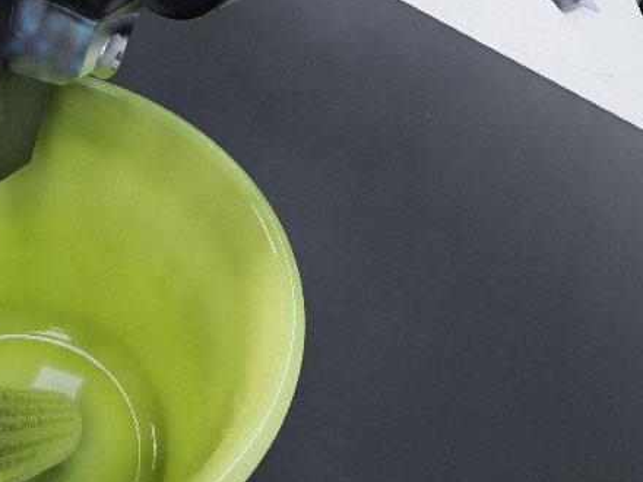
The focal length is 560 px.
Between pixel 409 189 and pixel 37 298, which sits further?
pixel 409 189

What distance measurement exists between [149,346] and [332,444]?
7.3 cm

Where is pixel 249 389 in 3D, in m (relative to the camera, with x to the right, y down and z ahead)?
(-0.011, 0.023, 0.085)

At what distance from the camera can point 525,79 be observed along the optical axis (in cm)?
45.8

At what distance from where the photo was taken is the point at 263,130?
0.275 meters

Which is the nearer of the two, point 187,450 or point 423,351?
point 187,450

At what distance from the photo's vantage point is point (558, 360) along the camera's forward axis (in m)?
0.261

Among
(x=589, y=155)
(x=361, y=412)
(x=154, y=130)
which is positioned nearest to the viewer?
(x=154, y=130)

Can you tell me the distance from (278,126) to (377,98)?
0.283 ft

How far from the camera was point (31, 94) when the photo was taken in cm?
8.7

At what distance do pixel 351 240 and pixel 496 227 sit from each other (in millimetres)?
96

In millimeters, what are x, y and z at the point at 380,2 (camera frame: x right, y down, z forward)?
(45, -187, 441)

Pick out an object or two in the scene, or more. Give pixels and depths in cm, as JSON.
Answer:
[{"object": "whiteboard marker", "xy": [25, 417], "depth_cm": 7.9}]

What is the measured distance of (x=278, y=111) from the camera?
0.291 m

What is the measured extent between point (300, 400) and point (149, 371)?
5.8cm

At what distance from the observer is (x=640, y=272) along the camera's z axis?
340 millimetres

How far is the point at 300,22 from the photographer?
0.364m

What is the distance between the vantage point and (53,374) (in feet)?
0.486
